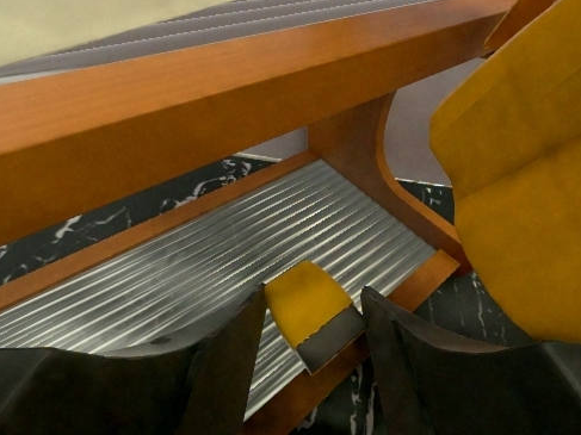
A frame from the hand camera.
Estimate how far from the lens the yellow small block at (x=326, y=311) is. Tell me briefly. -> 120 mm.
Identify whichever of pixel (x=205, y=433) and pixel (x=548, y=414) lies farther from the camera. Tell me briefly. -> The farther one is pixel (x=205, y=433).
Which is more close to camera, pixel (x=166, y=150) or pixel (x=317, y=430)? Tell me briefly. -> Pixel (x=166, y=150) is in front.
